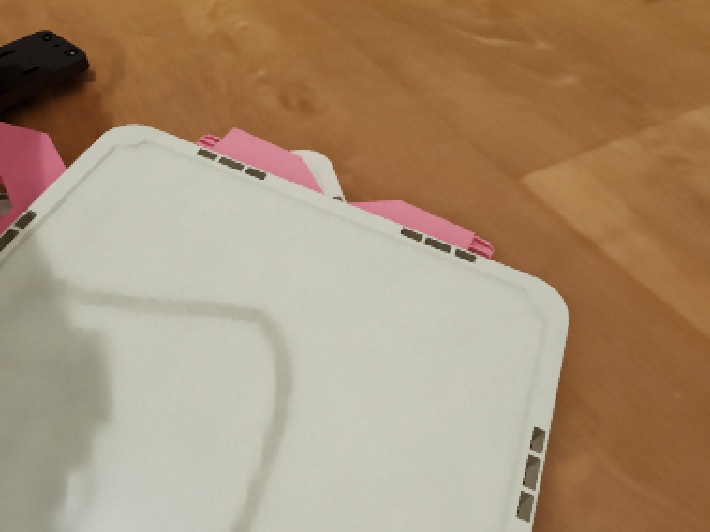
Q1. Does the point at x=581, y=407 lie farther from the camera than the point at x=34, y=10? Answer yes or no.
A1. No.

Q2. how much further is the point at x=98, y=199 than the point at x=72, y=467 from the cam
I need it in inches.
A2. 3.1

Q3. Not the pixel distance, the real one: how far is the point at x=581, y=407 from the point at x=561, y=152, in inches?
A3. 8.0

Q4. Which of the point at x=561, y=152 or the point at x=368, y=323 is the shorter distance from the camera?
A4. point at x=368, y=323

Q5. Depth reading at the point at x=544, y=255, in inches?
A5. 13.7

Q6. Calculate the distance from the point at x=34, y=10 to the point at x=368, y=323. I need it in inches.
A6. 20.1

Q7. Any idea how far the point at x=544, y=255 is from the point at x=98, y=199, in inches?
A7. 10.0

